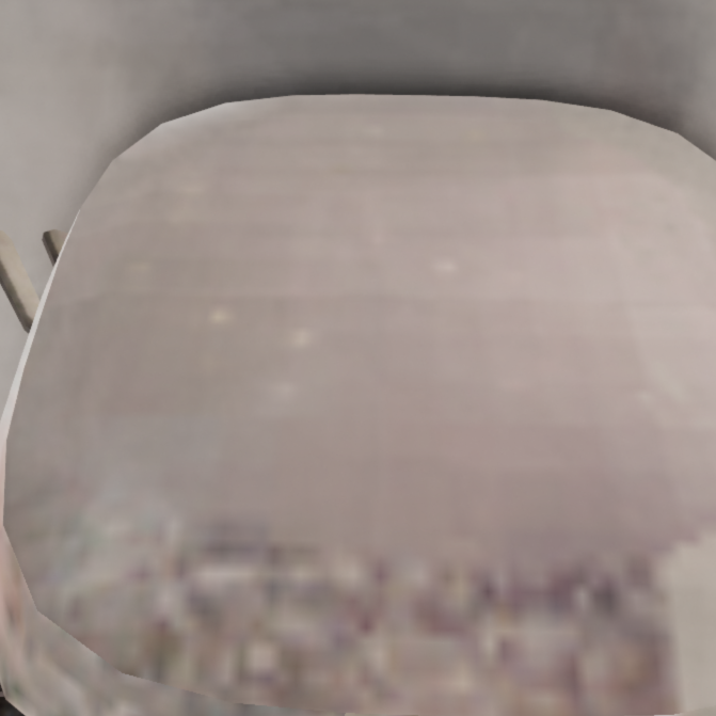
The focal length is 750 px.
Query: What distance is point x=243, y=303 from the camera at? I need it in meters. Roughly is fine. Digits only.
Result: 0.04
Query: So how far away from us is point x=632, y=110 in this picture? I need it in meters. Roughly is fine. Digits only.
Result: 0.07
Query: If I'm looking through this camera, how far away is point x=552, y=339? I need it in meters. Roughly is fine. Digits only.
Result: 0.04
Query: What's farther from the viewpoint: point x=569, y=543 or point x=646, y=88?
Result: point x=646, y=88
Query: I need the actual distance from point x=632, y=110 to point x=332, y=97, not the on-screen one. I need it in meters. Roughly is fine. Digits only.
Result: 0.03
Query: Tell me how far into the scene point x=439, y=386 sits, measured from the camera. I need it in meters. Roughly is fine. Digits only.
Result: 0.04
Query: Point x=332, y=97 — depth? I need it in meters. Roughly is fine. Digits only.
Result: 0.06
